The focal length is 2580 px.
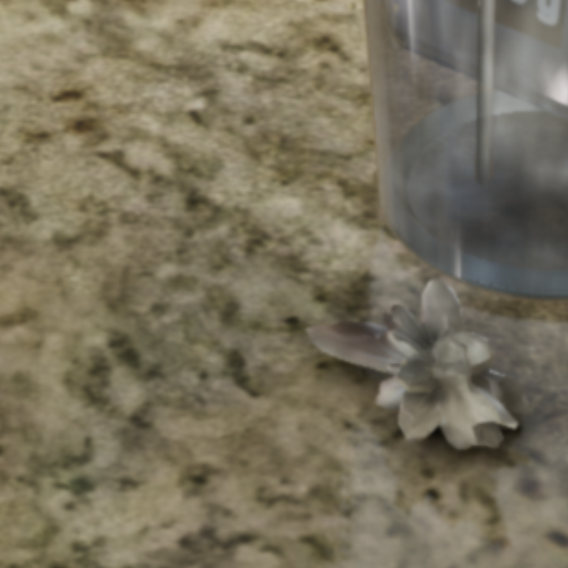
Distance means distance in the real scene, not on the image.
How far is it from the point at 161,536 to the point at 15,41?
17.0 cm

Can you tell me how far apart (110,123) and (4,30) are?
47 mm

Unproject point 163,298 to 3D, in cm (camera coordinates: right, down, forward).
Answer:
(-2.4, 0.3, 52.8)

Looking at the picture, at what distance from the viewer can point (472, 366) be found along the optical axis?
482 mm

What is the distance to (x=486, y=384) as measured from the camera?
1.590 ft

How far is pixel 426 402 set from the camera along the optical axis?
19.26 inches

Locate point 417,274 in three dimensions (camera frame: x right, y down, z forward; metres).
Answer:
(0.028, -0.002, 0.533)

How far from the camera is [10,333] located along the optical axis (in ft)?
1.704

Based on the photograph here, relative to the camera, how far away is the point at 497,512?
0.477m

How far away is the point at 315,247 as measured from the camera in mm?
541

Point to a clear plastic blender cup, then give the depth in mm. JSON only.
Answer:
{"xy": [534, 44], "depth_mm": 479}

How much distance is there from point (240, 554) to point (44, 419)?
53 millimetres

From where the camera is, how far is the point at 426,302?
0.497m

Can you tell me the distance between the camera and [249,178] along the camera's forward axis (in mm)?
560
